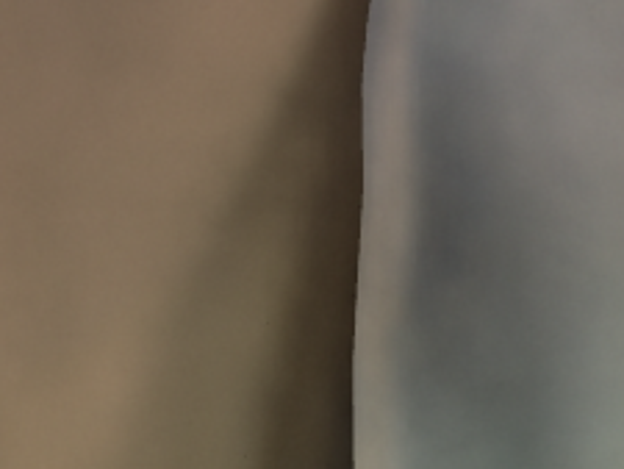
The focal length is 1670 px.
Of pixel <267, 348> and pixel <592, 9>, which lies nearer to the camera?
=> Pixel <592, 9>.
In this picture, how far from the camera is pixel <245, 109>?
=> 4.5 inches.
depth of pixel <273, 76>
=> 4.5 inches.
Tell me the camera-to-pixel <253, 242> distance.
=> 4.9 inches.
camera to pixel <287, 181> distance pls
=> 4.8 inches.
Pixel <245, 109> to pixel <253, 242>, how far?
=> 0.5 inches.
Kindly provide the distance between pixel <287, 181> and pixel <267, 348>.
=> 0.7 inches.
